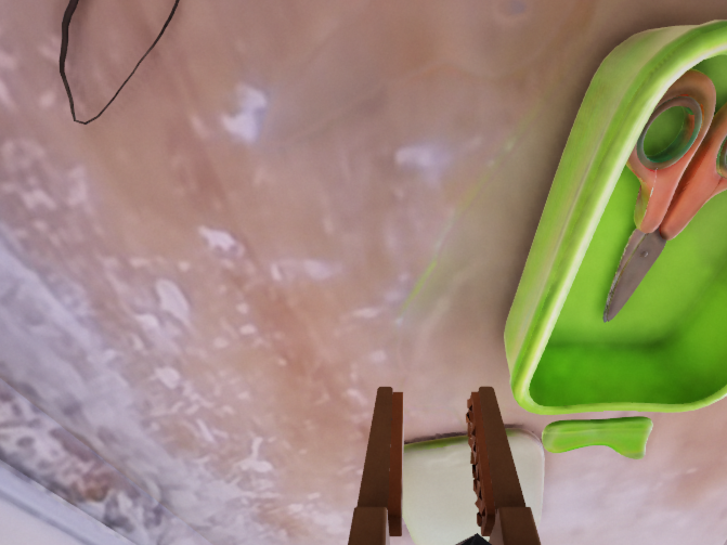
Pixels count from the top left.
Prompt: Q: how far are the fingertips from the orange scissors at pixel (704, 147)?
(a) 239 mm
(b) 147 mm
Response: (b) 147 mm

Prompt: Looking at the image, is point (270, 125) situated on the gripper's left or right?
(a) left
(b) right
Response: (a) left

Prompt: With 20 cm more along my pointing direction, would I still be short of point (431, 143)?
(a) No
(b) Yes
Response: (a) No

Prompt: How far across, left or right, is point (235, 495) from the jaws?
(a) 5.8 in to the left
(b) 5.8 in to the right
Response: (a) 5.8 in to the left

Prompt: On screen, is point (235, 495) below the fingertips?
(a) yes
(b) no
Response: (a) yes

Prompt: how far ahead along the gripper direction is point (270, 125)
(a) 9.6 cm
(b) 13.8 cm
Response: (a) 9.6 cm

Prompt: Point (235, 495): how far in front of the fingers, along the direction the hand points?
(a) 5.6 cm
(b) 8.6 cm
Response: (b) 8.6 cm

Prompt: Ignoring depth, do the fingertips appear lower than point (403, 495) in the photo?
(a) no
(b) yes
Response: (a) no

